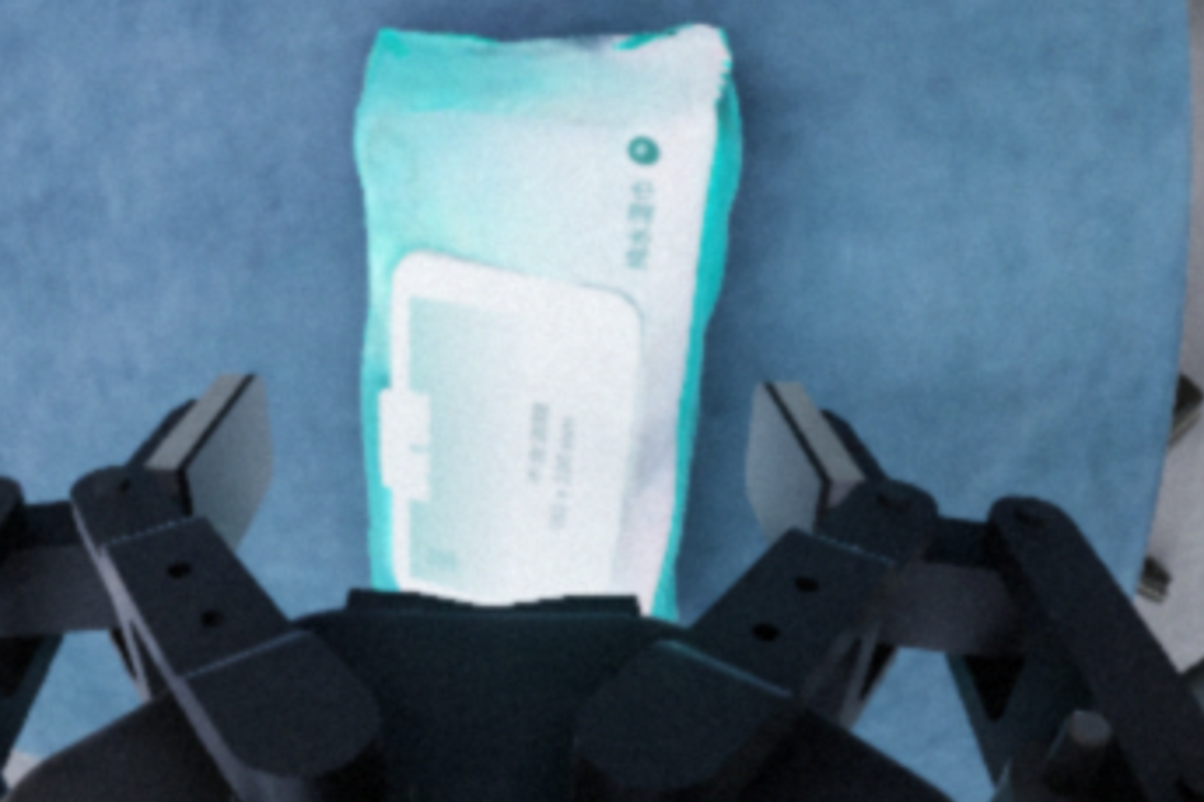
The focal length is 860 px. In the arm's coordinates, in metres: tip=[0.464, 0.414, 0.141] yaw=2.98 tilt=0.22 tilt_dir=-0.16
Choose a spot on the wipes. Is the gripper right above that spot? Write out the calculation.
Wipes: at (589, 337)
Where the gripper would land: (555, 336)
Error right in the image ≈ 0.008 m
Error up in the image ≈ 0.001 m
Image right, in the arm's axes = (cos(yaw), sin(yaw)) = (cos(2.98), sin(2.98)) = (-0.987, 0.161)
Image up, in the arm's axes = (-sin(yaw), cos(yaw)) = (-0.161, -0.987)
Move = error right × image right + error up × image up = 0.008 × (-0.987, 0.161) + 0.001 × (-0.161, -0.987) = (-0.008, 0.000) m
Goal = tip + move = (0.464, 0.414) + (-0.008, 0.000) = (0.456, 0.414) m
Length of the move = √((-0.008)² + 0.000²) = 0.008 m
Lined up (within 0.02 m)? 0.008 < 0.02, so yes
